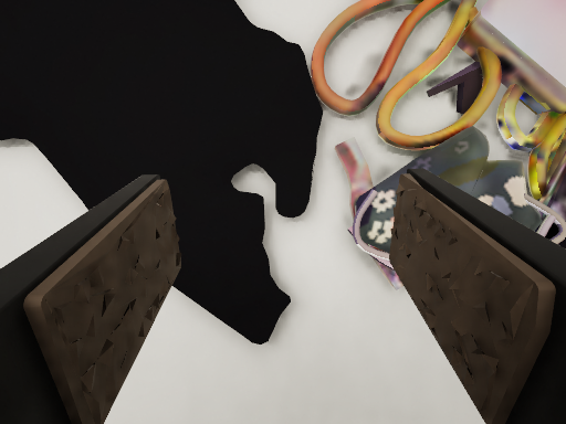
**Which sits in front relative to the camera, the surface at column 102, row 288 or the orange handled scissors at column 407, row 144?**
the surface at column 102, row 288

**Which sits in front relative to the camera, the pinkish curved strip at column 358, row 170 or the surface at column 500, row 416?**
the surface at column 500, row 416

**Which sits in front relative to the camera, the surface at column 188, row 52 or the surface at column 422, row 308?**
the surface at column 422, row 308

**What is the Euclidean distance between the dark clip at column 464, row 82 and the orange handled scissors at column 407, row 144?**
6.1 cm

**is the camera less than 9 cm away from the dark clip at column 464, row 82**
no

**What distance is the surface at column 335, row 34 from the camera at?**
20.7 cm

